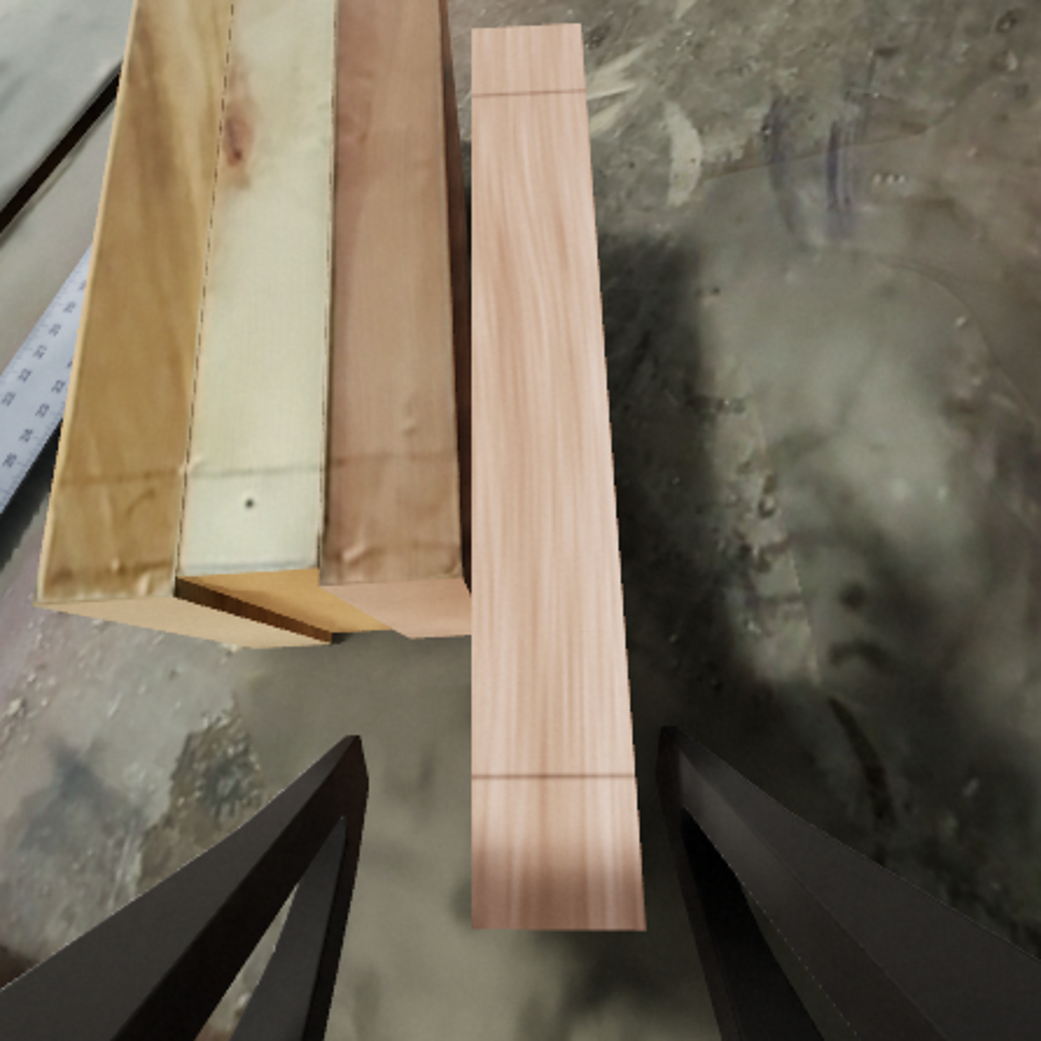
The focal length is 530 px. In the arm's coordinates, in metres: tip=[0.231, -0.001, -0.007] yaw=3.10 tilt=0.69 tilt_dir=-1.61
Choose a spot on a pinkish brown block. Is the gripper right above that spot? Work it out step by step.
Pinkish brown block: pixel (549, 460)
Spot straight below the gripper: (511, 736)
Gap right in the picture ≈ 0.009 m
Gap up in the picture ≈ 0.050 m
Picture right, in the arm's axes = (cos(yaw), sin(yaw)) = (cos(3.10), sin(3.10)) = (-0.999, 0.042)
Picture up, in the arm's axes = (-sin(yaw), cos(yaw)) = (-0.042, -0.999)
Move = gap right * picture right + gap up * picture up = 0.009 * (-0.999, 0.042) + 0.050 * (-0.042, -0.999) = (-0.011, -0.050) m
Goal = tip + move = (0.231, -0.001) + (-0.011, -0.050) = (0.220, -0.051) m
Distance to move = sqrt((-0.011)^2 + (-0.050)^2) = 0.051 m
Lined up (within 0.02 m)? 0.051 >= 0.02, so no
